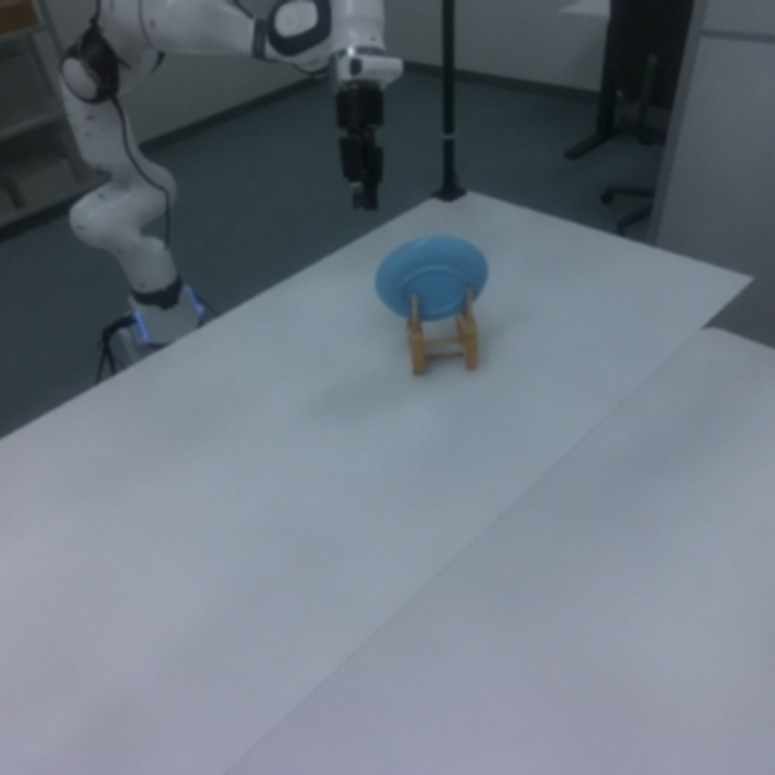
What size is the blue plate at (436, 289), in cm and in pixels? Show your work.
Actual span ≈ 19.6 cm
Edges: (373, 279), (488, 279)
Span in pixels = 488 - 373 = 115 px
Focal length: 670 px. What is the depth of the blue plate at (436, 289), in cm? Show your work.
Depth = focal length * actual span / span in pixels = 670 * 19.6 / 115 = 114.2 cm
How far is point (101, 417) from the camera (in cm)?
127.1
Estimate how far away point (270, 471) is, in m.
1.107
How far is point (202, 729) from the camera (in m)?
0.800
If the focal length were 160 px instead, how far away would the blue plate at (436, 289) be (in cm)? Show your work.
Depth = focal length * actual span / span in pixels = 160 * 19.6 / 115 = 27.3 cm
